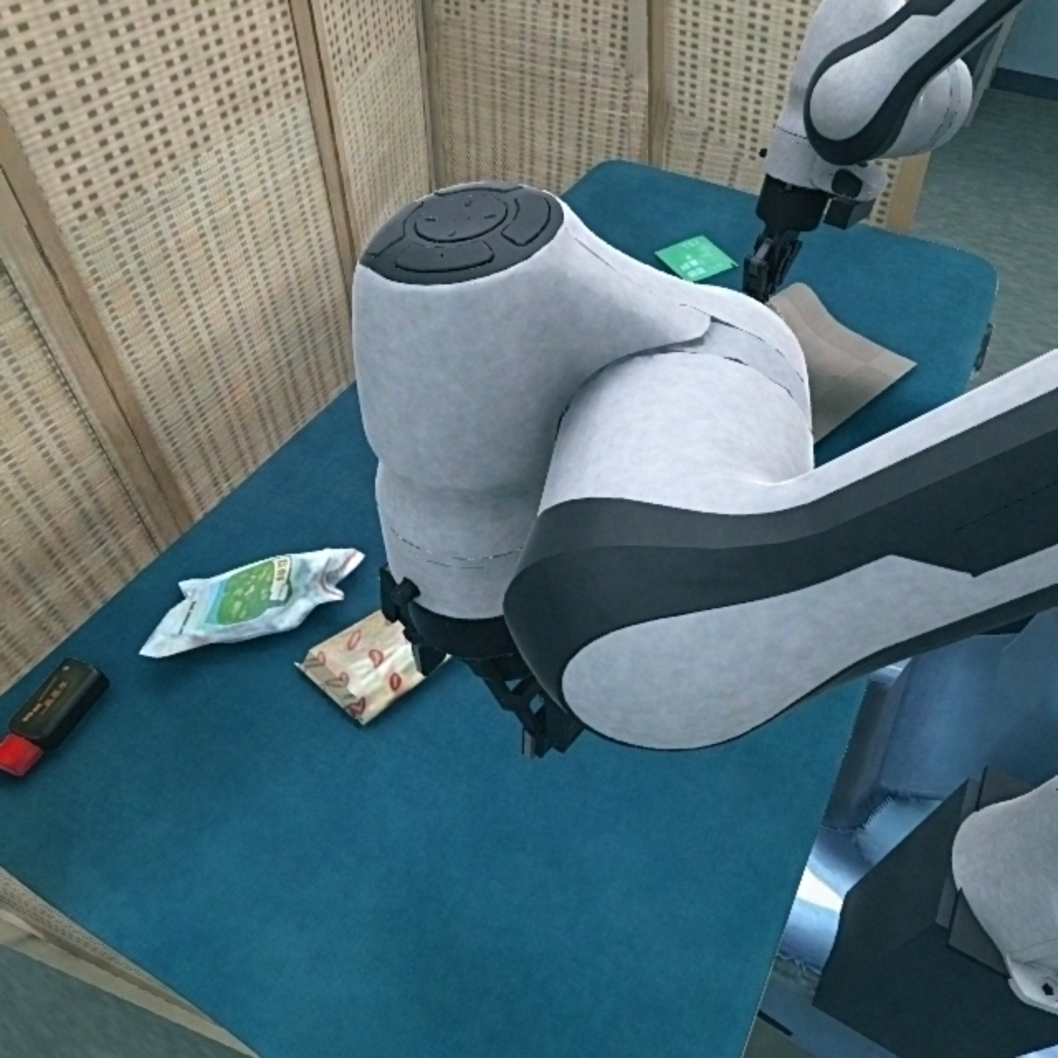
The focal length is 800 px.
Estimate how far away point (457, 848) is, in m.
0.670
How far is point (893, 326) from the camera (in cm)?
115.7
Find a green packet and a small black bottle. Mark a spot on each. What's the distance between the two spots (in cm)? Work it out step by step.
Green packet: at (686, 265), depth ≈ 124.0 cm
Small black bottle: at (78, 680), depth ≈ 73.1 cm
Difference across the image ≈ 85.6 cm
Depth difference = 124.0 - 73.1 = 50.9 cm
Straight-line distance = √(difference across the image² + depth difference²) = √(85.6² + 50.9²) = 99.6 cm
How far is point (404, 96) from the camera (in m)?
1.536
